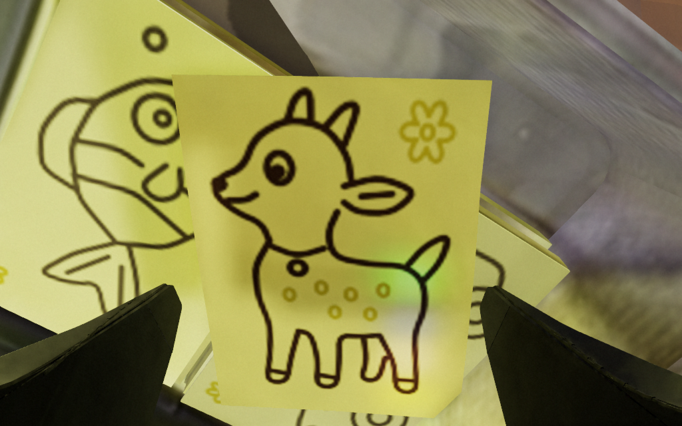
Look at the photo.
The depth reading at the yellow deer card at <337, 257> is 6.2 in.
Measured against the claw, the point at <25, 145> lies left.
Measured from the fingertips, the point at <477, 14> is 3.0 in away.
